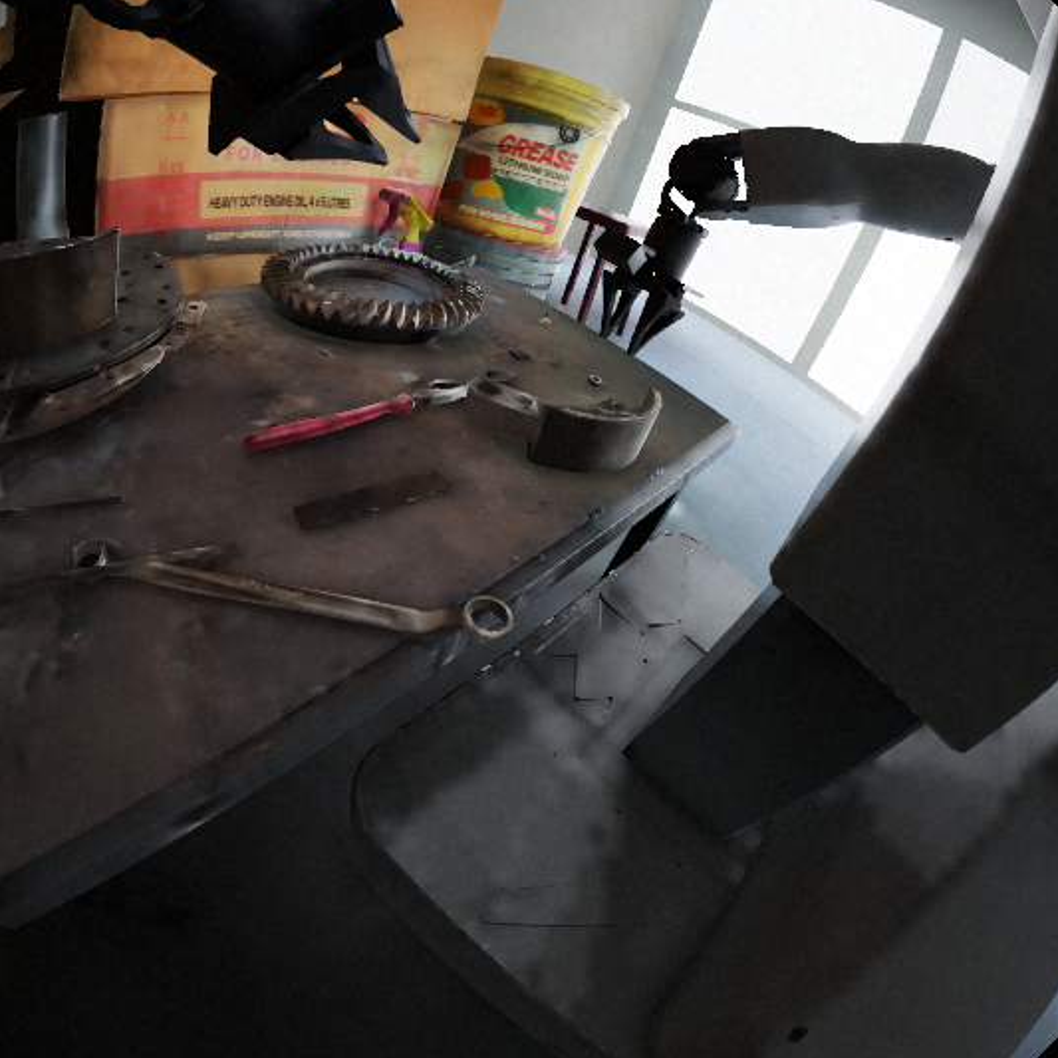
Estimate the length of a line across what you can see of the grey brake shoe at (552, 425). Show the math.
Real size ≈ 15.4 cm
Edge pixels: (474, 421), (648, 432)
Size in pixels = √((648 - 474)² + (432 - 421)²) = 174 px
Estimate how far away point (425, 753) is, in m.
0.335
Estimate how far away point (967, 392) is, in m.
0.133
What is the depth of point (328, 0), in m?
0.128
